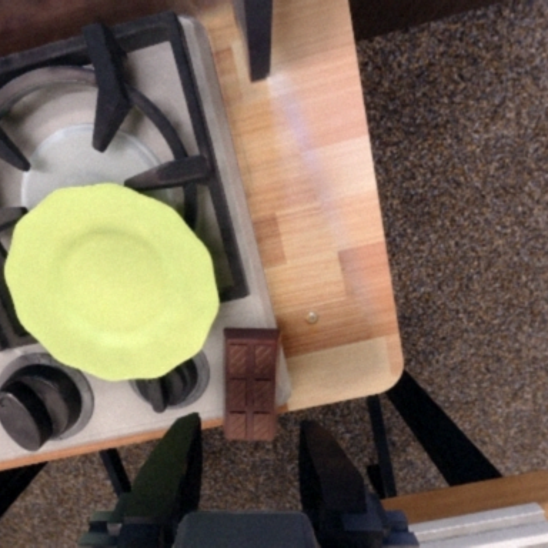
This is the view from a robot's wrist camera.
From the tips of the fingers, how far forward along the approach axis is the brown chocolate bar at column 246, row 353? Answer in a sentence. -> Along where the gripper points, the separation between its tips and the brown chocolate bar at column 246, row 353 is 1.3 inches.
Can you see if the yellow green plate at column 149, row 273 is left of the fingertips? True or false? -> true
The spot at pixel column 281, row 224: how do the jaws need to move on all three axes to get there? Answer in a sentence. -> In gripper coordinates, the offset from the fingertips to the spot at pixel column 281, row 224 is 0.7 inches right, 3.5 inches up and 2.3 inches forward.
How far away does the stove knob at column 40, row 390 sit from the point where this was shot? Answer in a sentence. -> From the viewpoint of this photo, the stove knob at column 40, row 390 is 6.5 inches away.
How far forward along the gripper's pointing direction does the yellow green plate at column 149, row 273 sit relative to the gripper's fingertips? Answer in a sentence. -> Counting only the direction the gripper points, the yellow green plate at column 149, row 273 is ahead of the jaw tips by 1.0 inches.
What lateral offset separates the brown chocolate bar at column 246, row 353 from the gripper's fingertips? Answer in a sentence. -> The horizontal offset in the image from the tool tip to the brown chocolate bar at column 246, row 353 is 0.1 inches left.
pointing at the spot at pixel column 12, row 27: required horizontal and vertical move
Answer in a sentence. -> Relative to where the gripper currently aims, the spot at pixel column 12, row 27 lies 4.8 inches left and 7.5 inches up.
In the image from the wrist camera, what shift lines the gripper up on the spot at pixel column 233, row 109? Answer in a sentence. -> Before approaching the spot at pixel column 233, row 109, the arm must first move 0.4 inches left and 5.9 inches up.
